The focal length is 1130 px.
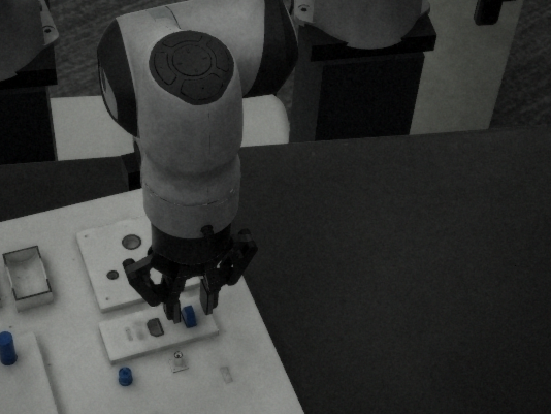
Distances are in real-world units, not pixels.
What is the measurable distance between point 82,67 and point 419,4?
4.006 ft

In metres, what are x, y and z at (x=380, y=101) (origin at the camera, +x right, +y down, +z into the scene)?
(0.145, -0.145, 1.557)

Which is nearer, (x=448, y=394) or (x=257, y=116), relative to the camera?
(x=448, y=394)

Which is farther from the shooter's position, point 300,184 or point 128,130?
point 300,184

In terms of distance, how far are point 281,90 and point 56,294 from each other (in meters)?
1.393

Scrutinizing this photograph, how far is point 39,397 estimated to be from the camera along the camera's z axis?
1.110 meters

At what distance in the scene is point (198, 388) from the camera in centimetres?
114.2

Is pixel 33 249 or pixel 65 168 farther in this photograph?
pixel 65 168

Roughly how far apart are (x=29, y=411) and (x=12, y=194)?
0.304 metres

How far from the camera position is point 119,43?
971 millimetres

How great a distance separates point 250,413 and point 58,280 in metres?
0.263

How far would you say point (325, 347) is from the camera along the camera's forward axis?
119.1 cm

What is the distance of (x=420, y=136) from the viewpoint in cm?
140.5

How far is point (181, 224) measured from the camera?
39.26 inches

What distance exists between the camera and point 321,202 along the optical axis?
1.324 meters

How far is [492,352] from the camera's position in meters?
1.199

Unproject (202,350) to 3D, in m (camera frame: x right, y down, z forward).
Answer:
(-0.075, 0.149, 1.172)

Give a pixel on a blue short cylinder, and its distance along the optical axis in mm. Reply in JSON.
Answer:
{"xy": [7, 358], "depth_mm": 1124}
